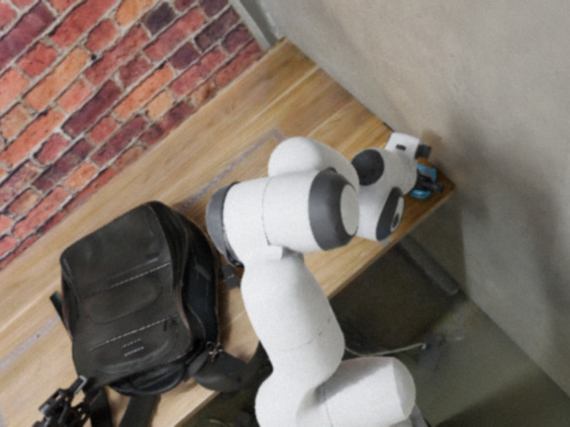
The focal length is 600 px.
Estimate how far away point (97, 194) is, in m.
1.772
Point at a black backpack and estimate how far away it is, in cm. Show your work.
Pixel: (142, 342)
Edge pixels: (118, 216), (177, 385)
Span in the image = √((177 − 118)² + (385 − 216)²) = 179 px
Real span ≈ 43.0 cm
Distance = focal length × real span ÷ span in the image = 600 × 43.0 ÷ 179 = 144.1 cm
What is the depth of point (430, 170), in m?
1.420
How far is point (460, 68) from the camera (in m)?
0.985
